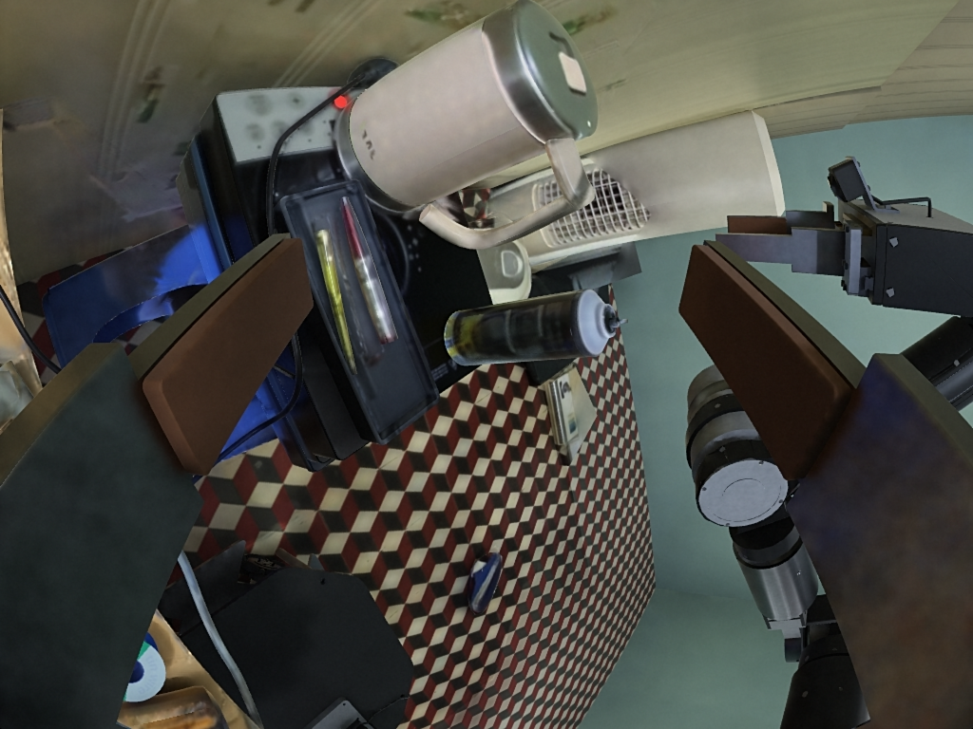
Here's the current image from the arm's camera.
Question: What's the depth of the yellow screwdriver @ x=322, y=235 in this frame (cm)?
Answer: 36.9 cm

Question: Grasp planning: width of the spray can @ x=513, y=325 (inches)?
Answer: 2.6 in

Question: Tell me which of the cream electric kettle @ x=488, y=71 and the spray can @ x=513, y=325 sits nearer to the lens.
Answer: the cream electric kettle

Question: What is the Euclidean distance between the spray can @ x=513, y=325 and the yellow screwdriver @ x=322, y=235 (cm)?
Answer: 21.4 cm

